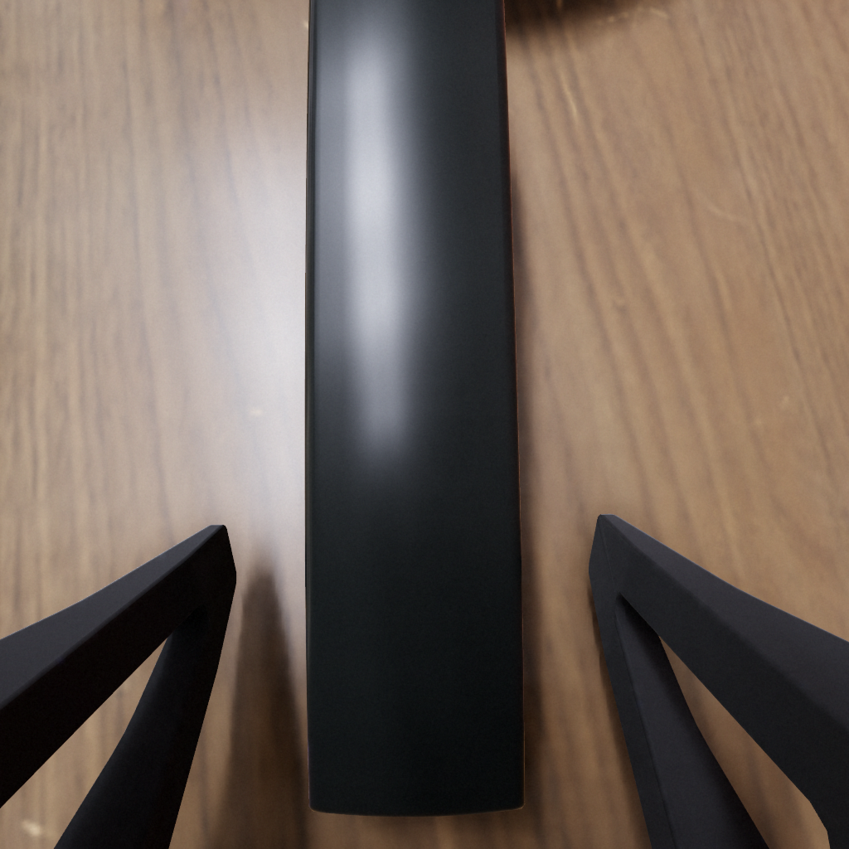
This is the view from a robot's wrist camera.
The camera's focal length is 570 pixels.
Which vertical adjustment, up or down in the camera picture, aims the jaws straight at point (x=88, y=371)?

I'd say up.

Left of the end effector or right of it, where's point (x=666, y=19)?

Easy: right.

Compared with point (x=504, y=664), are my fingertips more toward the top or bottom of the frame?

The fingertips are nearer the top of the frame than point (x=504, y=664).

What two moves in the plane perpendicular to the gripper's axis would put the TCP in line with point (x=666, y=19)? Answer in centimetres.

You'd move 6.5 cm to the right and 9.2 cm up.

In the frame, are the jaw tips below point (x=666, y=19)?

Yes.

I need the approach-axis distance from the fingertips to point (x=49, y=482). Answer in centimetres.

Still 2.0 cm.

